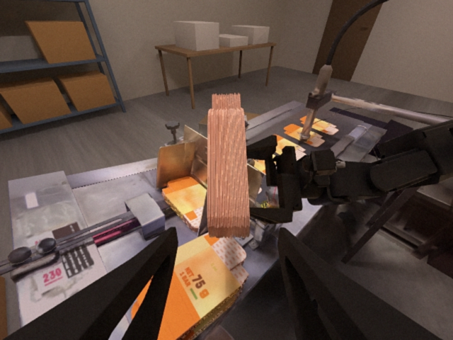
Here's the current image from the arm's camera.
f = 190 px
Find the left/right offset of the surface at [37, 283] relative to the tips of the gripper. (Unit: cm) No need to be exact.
Around 30 cm to the left.

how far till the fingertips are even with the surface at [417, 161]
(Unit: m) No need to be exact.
0.22 m in the pointing direction.

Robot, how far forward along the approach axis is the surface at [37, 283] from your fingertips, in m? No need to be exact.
Approx. 0.10 m.

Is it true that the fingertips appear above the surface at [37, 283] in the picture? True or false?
True.

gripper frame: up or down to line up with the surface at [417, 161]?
You'd move down.

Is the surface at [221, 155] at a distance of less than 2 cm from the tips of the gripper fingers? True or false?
false

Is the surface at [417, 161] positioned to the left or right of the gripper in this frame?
Right.

